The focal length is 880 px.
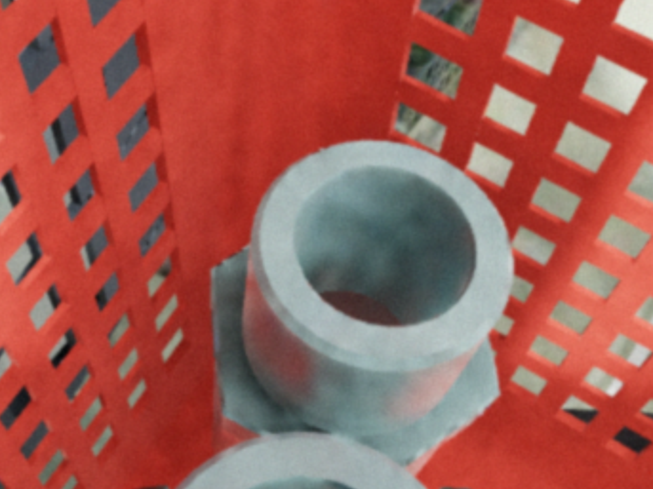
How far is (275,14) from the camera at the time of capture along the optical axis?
93 mm

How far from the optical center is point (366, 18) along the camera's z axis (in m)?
0.09

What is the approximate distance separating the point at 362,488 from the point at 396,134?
0.05 metres

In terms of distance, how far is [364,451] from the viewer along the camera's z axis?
0.07 metres

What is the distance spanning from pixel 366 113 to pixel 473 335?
0.109 ft

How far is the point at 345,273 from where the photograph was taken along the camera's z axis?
0.350 feet

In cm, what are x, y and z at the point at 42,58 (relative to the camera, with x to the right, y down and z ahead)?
(-5.0, -3.3, 15.3)

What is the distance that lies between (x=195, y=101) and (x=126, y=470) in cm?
5.9

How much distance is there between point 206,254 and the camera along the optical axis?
11.6 cm

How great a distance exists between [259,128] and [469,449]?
6.4cm

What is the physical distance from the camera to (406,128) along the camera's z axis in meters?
0.93

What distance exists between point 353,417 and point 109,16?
0.04 meters

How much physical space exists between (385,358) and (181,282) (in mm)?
43

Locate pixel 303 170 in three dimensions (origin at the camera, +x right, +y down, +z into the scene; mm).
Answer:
(-2, -7, 87)

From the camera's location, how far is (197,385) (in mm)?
135

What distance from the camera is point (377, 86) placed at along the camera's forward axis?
0.10 metres

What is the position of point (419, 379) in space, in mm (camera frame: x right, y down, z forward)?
(9, 13, 82)

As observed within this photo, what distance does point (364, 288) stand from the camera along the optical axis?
0.11 metres
